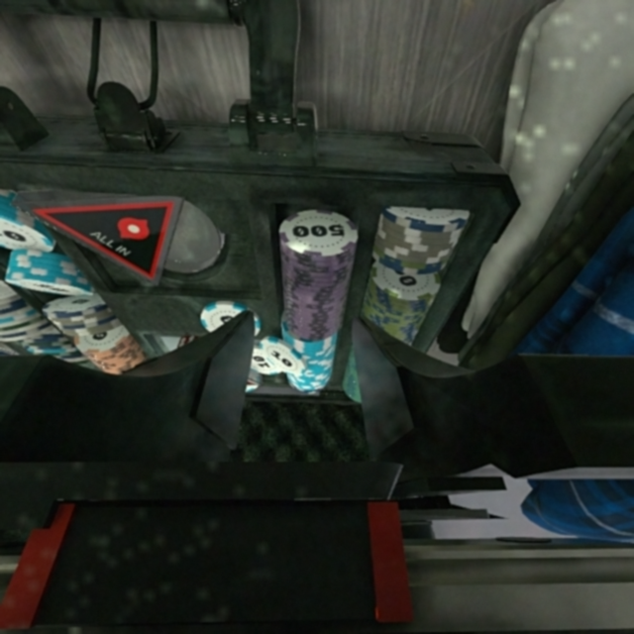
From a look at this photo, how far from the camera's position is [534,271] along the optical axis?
13.9 cm

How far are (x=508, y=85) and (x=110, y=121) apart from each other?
178 millimetres

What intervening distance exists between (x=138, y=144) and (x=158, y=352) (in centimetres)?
16.5

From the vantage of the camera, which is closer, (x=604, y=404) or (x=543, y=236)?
(x=604, y=404)

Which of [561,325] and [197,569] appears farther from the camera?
[561,325]

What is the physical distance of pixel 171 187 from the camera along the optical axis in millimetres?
125

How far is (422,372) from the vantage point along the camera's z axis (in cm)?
6.9

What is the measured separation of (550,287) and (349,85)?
0.440ft

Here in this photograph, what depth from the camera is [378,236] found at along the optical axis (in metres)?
0.138

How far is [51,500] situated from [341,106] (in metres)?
0.175

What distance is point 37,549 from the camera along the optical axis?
0.92 inches

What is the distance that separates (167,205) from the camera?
5.30 inches

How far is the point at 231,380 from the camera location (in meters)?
0.107

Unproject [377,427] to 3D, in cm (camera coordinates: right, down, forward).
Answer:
(2.2, 3.9, 10.2)

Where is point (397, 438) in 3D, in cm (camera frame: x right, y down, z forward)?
(2.2, 3.4, 7.9)

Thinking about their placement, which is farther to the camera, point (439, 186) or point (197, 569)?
point (439, 186)

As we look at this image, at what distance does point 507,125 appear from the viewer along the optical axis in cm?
12.9

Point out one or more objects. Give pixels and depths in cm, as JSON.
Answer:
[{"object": "blue poker chips", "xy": [26, 266], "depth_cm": 15.5}, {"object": "grey poker chips", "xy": [416, 243], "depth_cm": 12.4}, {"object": "triangular sign", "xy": [133, 222], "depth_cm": 13.9}, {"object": "purple poker chip roll", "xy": [309, 303], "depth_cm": 15.5}]
